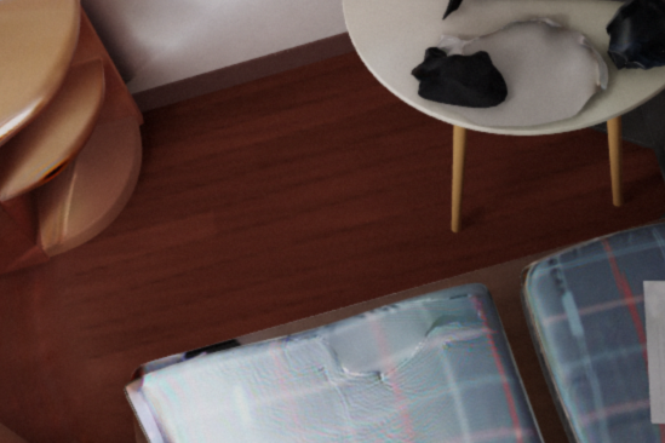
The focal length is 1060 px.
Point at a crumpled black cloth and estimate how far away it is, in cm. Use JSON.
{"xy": [458, 86], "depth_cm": 219.4}
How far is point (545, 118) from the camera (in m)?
2.168
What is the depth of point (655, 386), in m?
2.067
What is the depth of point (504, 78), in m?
2.226
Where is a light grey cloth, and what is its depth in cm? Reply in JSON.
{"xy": [548, 91], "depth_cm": 219.2}
